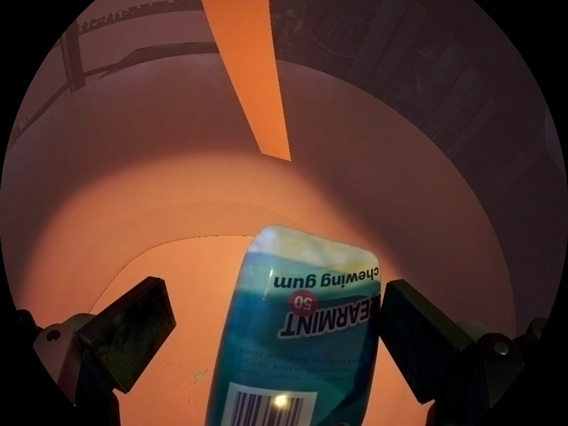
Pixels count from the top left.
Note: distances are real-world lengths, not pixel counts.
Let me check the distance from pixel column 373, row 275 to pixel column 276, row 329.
4 centimeters.
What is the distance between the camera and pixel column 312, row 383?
4 centimeters.
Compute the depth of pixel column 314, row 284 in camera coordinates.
6 centimeters.
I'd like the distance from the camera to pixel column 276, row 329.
5 centimeters.
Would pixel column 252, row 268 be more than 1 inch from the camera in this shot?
Yes.
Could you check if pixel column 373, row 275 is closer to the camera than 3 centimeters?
No.
